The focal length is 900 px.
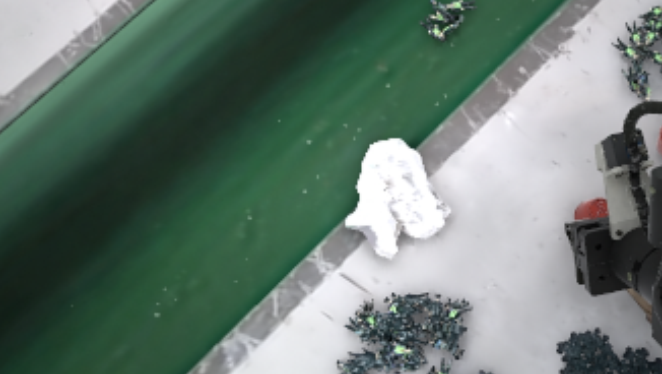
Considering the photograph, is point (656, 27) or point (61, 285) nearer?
point (61, 285)

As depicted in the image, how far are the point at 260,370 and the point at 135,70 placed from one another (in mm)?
361

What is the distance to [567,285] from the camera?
0.92 m

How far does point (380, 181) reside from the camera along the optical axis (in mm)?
925

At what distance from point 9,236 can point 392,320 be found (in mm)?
408

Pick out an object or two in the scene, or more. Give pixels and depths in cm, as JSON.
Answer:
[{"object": "white cloth rag", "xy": [388, 204], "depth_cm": 92.1}]

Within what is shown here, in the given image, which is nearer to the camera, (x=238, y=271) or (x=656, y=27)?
(x=238, y=271)

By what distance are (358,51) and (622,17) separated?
0.30 m

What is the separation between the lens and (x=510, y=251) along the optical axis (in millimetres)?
928

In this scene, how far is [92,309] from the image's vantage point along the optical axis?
3.002 feet

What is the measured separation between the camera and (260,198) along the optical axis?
952mm

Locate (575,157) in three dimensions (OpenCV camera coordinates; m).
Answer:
(0.260, -0.031, 0.960)

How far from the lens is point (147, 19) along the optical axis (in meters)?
1.02

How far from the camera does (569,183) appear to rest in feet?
3.12

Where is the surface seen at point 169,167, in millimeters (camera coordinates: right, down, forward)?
(-172, -21, 963)

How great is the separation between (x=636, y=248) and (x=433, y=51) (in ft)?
1.11

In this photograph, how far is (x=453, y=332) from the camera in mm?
885
